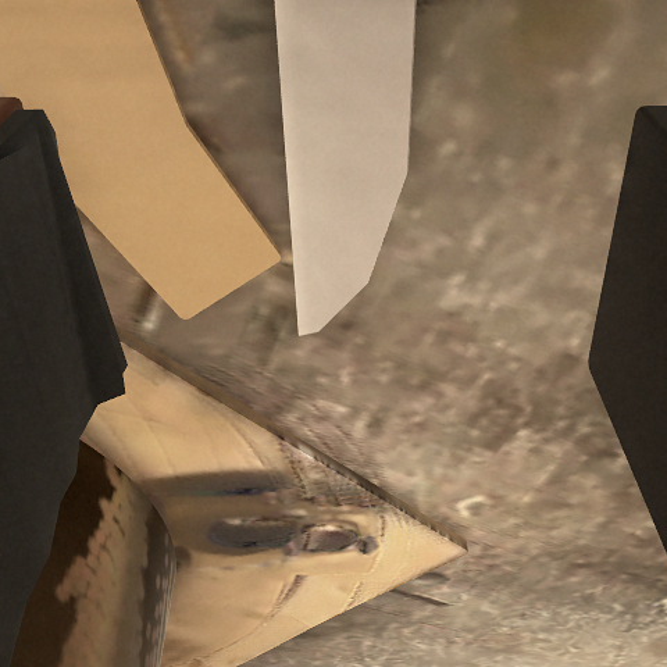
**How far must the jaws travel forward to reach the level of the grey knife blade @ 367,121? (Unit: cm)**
5.2

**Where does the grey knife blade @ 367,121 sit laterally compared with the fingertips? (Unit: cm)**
0.3 right

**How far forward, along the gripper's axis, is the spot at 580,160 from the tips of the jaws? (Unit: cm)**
5.5

